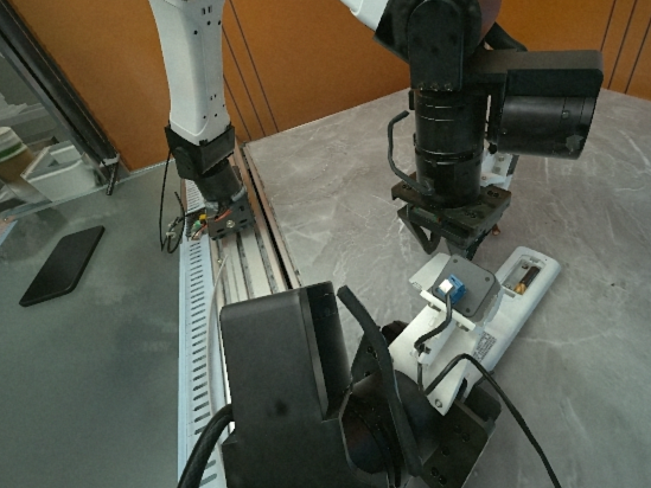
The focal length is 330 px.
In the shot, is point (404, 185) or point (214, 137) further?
point (214, 137)

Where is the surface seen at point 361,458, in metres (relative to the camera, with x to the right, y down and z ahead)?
(0.019, 0.104, 0.170)

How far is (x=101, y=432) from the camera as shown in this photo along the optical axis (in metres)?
0.364

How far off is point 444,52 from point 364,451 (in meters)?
0.235

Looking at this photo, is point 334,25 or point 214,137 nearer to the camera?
point 214,137

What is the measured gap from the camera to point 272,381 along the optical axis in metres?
0.147

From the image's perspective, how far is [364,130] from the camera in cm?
69.2

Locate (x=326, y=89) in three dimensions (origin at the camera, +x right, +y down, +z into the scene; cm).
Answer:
(0.9, -40.9, 81.8)

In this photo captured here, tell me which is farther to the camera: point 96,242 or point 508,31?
point 508,31

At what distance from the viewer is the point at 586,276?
333mm

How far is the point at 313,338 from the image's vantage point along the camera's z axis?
0.519ft

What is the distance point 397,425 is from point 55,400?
0.406 metres

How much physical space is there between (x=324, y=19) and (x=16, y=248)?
779 millimetres

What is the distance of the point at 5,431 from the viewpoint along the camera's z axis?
0.394m

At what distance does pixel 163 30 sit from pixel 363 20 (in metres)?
0.238

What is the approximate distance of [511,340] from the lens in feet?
0.981

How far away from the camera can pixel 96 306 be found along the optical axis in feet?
1.636
